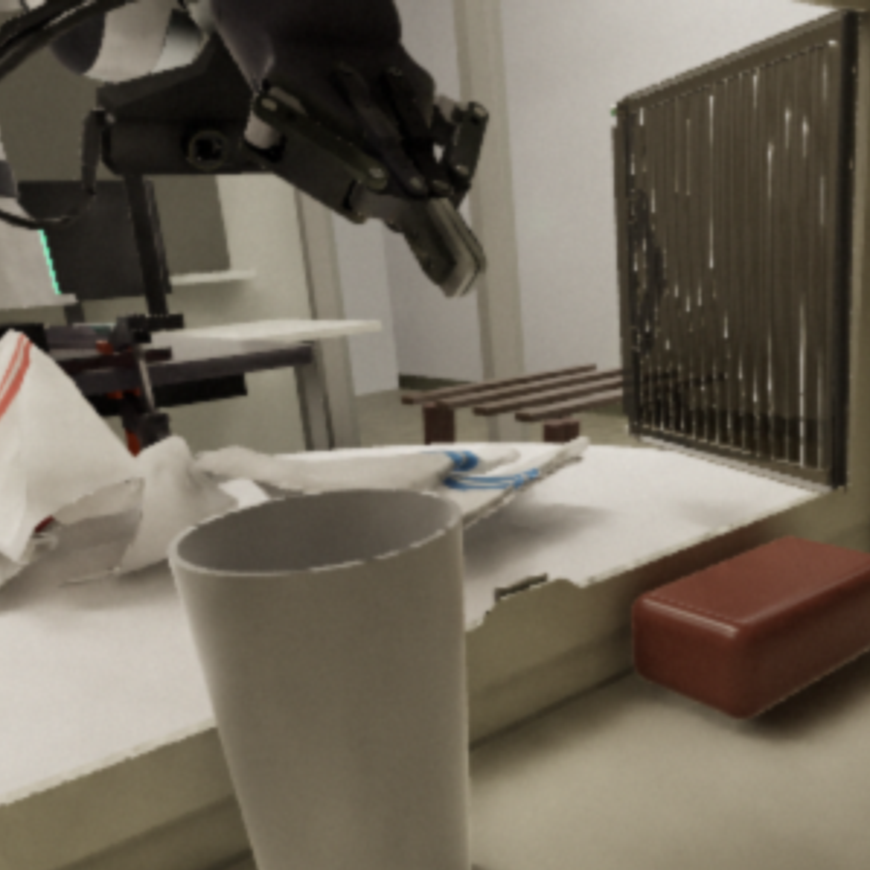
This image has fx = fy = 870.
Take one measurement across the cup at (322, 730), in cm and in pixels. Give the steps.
Actual span ≈ 5.5 cm
Opposite edges: (227, 758), (465, 690)
Span in the image = sqrt((465 - 227)^2 + (758 - 690)^2) = 248 px
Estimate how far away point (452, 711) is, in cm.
19.9
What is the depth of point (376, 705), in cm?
18.2
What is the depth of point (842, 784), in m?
0.258
